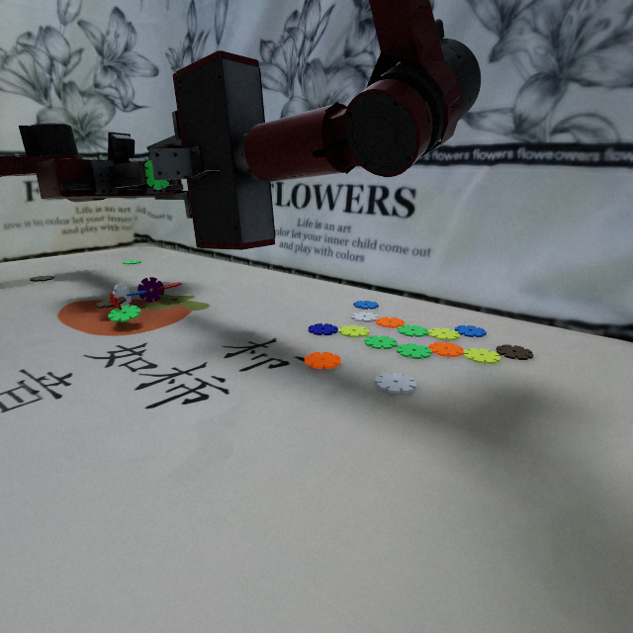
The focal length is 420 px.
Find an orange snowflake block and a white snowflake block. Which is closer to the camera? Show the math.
Orange snowflake block: at (328, 361), depth ≈ 37.8 cm
White snowflake block: at (394, 382), depth ≈ 34.1 cm
Compare the depths: 34.1 < 37.8
Closer to the camera: white snowflake block
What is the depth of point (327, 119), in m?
0.290
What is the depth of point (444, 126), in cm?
27.9
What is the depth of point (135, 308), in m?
0.473
